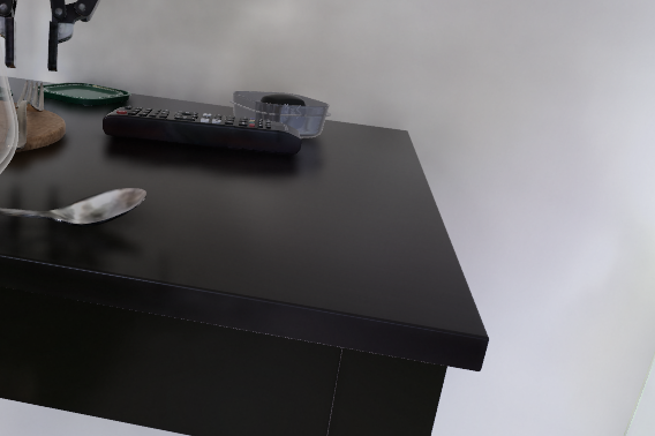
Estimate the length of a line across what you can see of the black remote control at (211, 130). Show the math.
Physical size ≈ 17.2 cm
Opposite edges: (103, 118), (301, 140)
Size in the image = √((301 - 103)² + (140 - 118)²) = 199 px
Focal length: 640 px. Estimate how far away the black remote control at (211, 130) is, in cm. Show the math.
Distance = focal length × physical size / size in the image = 640 × 17.2 / 199 = 55.3 cm
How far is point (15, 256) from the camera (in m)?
0.311
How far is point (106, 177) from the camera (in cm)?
45.0
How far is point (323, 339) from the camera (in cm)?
29.7
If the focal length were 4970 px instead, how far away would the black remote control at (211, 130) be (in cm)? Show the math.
Distance = focal length × physical size / size in the image = 4970 × 17.2 / 199 = 429.6 cm
